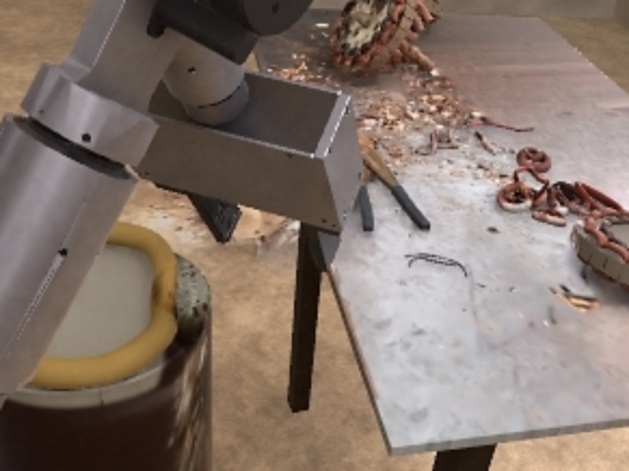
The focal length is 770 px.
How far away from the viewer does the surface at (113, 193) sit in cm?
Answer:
30.0
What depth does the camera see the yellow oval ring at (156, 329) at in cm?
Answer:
107.5
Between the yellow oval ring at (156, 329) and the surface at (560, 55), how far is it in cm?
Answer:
80.0
